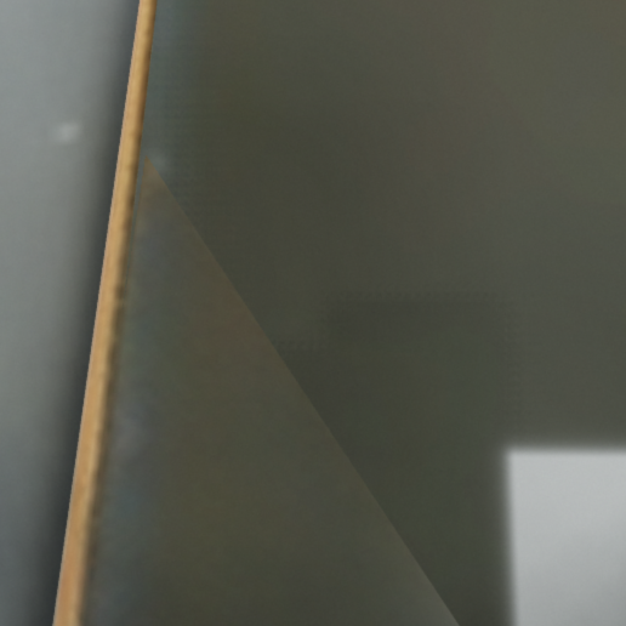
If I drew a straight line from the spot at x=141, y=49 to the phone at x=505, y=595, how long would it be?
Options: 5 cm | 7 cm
7 cm
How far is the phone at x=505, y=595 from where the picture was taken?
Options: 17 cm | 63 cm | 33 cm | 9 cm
9 cm
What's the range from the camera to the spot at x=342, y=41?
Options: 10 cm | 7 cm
10 cm
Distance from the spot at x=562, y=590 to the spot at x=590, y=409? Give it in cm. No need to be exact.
2 cm
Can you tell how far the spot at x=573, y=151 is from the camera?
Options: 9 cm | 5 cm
9 cm
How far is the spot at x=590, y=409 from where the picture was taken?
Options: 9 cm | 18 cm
9 cm
